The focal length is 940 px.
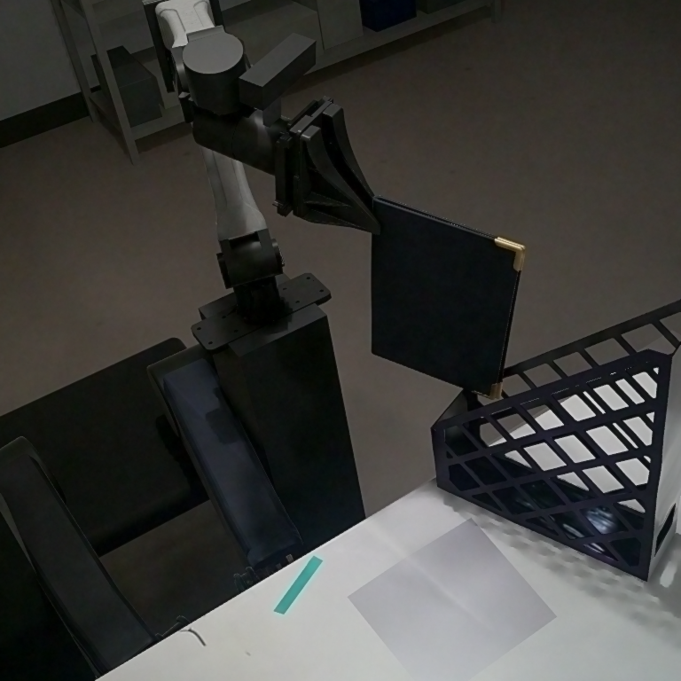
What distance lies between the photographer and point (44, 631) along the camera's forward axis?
4.479ft

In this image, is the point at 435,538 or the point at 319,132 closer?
the point at 319,132

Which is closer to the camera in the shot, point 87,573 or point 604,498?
point 604,498

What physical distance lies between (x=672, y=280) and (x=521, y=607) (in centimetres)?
172.8

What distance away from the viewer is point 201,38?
88.0 centimetres

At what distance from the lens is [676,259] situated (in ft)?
8.287

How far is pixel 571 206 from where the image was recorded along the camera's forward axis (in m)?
2.784

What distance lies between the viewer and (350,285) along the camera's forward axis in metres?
2.638

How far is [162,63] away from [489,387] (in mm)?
576

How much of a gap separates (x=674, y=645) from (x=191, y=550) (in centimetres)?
130.1

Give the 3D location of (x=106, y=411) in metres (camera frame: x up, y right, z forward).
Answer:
(-0.128, -0.421, 1.701)

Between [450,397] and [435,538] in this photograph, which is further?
[450,397]

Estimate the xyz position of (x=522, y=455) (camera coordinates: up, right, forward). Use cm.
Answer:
(-11.3, 17.9, 93.1)

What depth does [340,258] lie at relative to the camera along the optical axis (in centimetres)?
274.6

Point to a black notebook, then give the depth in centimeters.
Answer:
[448,322], 95.8 centimeters

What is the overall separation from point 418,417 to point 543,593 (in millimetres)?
1275

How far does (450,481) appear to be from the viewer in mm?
1038

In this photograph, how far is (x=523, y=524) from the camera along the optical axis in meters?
1.002

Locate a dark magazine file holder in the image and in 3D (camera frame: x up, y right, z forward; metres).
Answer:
(567, 515), at (-0.186, 0.241, 1.004)
